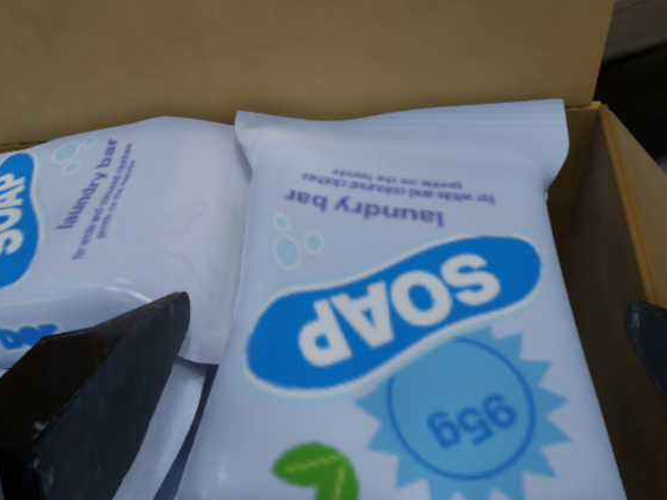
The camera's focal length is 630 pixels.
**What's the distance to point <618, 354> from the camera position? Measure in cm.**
15.4cm

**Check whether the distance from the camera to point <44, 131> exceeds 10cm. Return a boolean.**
true

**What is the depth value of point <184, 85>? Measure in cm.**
17.4cm

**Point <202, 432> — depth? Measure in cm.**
9.6cm

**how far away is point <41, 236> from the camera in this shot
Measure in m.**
0.154m

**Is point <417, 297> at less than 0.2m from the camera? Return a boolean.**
true

